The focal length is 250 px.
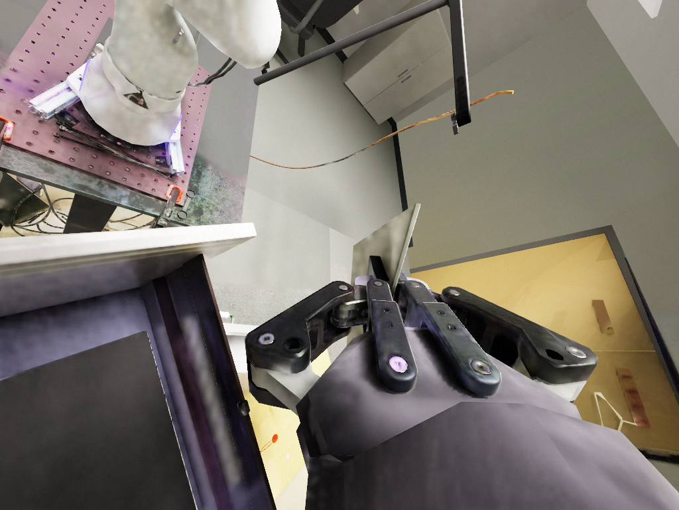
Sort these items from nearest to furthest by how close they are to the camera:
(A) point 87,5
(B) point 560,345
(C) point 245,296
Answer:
(B) point 560,345
(A) point 87,5
(C) point 245,296

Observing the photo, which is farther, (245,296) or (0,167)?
(245,296)

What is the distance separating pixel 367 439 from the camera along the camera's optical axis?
0.197 feet

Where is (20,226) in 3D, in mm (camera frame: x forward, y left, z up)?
(838, 1089, 96)

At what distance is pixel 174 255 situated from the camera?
240 mm

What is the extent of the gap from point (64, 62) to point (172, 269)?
53.4cm

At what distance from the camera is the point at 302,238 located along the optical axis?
2.075 meters

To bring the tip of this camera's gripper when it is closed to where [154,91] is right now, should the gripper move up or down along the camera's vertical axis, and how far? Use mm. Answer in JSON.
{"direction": "up", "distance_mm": 296}

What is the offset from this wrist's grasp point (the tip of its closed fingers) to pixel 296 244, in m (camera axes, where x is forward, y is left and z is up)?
(1.833, 0.385, 0.100)

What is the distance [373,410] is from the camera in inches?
2.63

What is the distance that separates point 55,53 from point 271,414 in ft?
2.825

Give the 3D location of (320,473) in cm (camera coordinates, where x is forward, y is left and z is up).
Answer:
(5.3, 0.4, -4.7)

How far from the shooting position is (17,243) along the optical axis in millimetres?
140

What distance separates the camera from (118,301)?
379 mm

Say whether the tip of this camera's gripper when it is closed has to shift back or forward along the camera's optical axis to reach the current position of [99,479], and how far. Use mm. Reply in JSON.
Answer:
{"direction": "forward", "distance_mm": 95}

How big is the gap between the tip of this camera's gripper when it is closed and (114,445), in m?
0.376

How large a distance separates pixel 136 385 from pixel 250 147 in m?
0.718

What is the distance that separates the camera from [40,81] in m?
0.450

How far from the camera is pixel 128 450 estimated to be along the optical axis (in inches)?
11.59

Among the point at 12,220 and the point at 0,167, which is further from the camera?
the point at 12,220

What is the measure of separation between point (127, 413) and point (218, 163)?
2.018 ft

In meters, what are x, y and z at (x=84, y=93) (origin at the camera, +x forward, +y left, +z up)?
(0.456, 0.474, 0.300)

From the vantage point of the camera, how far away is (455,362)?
7.9 centimetres

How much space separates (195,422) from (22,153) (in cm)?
53.6

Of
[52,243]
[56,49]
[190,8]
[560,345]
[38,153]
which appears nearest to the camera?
[560,345]

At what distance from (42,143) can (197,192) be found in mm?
258

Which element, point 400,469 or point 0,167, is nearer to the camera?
point 400,469
